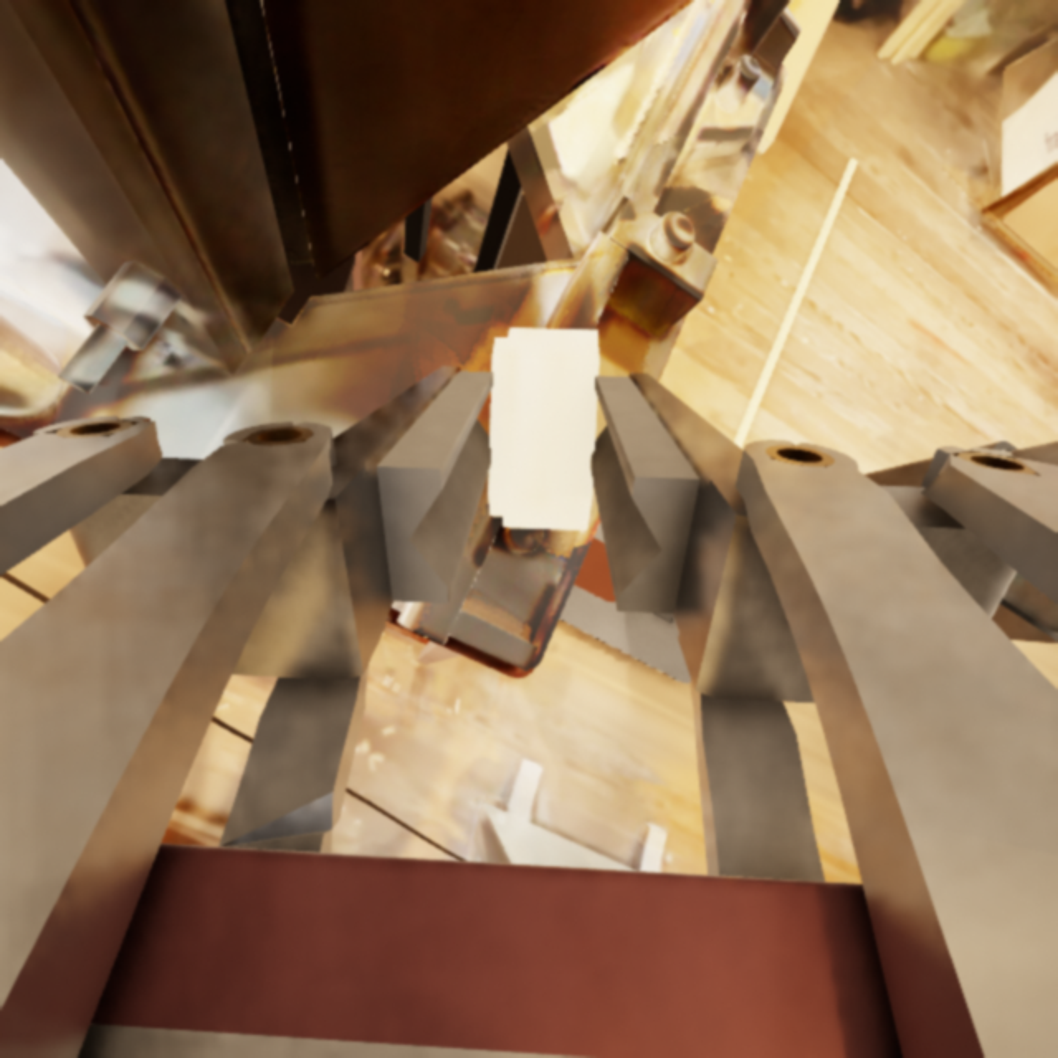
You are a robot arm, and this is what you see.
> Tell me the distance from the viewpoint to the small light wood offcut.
about 11.6 cm
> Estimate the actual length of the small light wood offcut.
about 4.7 cm
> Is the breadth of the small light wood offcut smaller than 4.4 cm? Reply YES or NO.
YES
